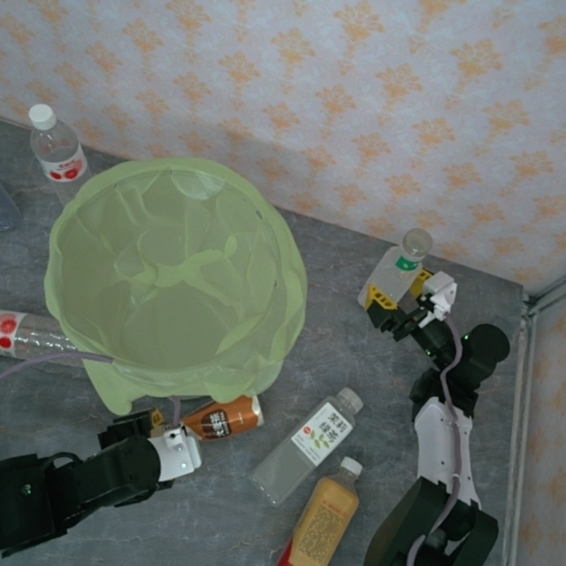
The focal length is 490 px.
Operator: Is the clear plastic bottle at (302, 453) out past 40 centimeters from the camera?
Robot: yes
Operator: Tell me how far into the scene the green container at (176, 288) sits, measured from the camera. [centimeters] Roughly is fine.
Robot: about 81 centimeters
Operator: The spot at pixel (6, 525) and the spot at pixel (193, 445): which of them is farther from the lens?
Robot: the spot at pixel (193, 445)
